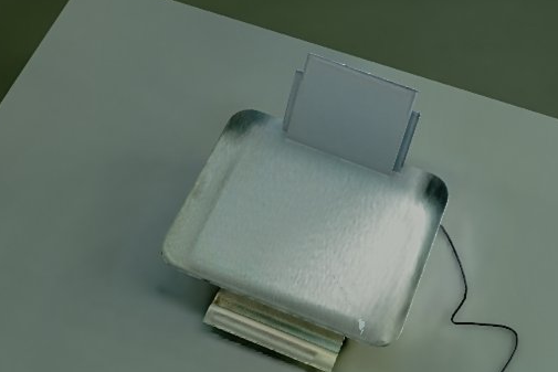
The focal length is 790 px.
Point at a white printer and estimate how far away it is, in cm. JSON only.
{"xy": [339, 234], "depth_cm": 137.1}
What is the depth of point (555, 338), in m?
1.463
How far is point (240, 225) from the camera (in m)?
1.367
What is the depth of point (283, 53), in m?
1.747
